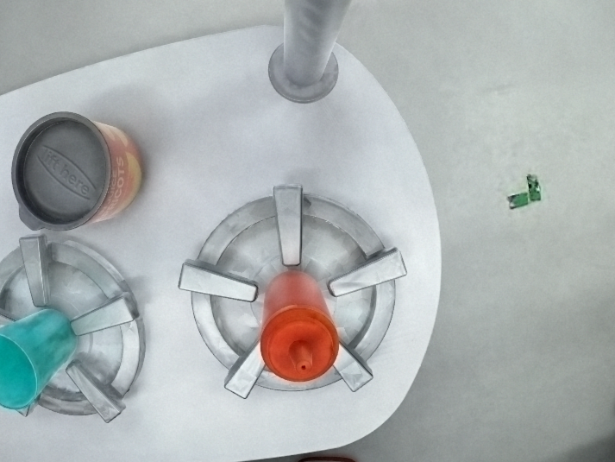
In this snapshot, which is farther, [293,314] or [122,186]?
[122,186]

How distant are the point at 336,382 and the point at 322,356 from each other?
0.124 m

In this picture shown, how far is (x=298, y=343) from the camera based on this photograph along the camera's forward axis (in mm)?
182

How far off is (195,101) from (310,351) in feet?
0.580

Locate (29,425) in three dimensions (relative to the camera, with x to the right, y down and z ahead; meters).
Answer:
(-0.226, 0.157, 0.290)

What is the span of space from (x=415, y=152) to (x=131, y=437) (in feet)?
0.953

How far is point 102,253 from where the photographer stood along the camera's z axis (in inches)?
10.95

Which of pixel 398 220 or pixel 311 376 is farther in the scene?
pixel 398 220

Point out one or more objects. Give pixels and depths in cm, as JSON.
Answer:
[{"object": "red ketchup bottle", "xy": [294, 287], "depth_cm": 22.8}, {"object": "apricot can", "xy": [115, 137], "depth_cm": 23.7}, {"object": "teal cup", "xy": [38, 346], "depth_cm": 21.7}]

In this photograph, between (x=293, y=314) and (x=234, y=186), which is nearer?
(x=293, y=314)

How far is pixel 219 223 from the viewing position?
0.898ft

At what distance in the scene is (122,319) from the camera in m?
0.258

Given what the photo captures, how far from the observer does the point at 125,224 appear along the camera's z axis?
0.908ft

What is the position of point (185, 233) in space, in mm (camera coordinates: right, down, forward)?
(-79, 1, 280)

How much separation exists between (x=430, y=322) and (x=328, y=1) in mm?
228

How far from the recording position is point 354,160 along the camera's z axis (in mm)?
280

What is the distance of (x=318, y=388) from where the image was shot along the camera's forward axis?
0.297 meters

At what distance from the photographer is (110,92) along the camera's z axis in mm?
266
